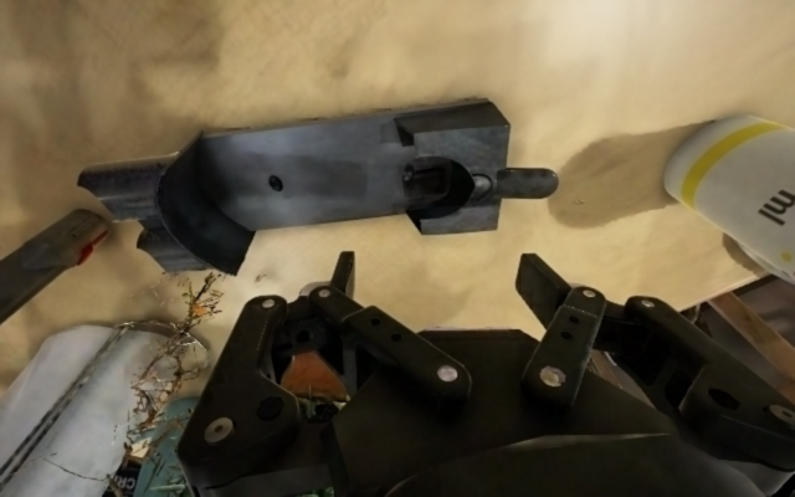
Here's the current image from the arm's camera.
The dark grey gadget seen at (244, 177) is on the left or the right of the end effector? left
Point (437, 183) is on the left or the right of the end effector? right
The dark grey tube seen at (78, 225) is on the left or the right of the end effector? left
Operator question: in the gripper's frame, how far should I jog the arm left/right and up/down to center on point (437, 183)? 1.9 cm right, 1.4 cm up
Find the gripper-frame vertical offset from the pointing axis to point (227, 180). 1.6 cm up
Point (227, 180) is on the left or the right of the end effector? left
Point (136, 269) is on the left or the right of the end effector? left
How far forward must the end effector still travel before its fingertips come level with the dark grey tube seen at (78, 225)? 12.2 cm
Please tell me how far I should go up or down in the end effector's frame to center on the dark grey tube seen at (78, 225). 2.4 cm down
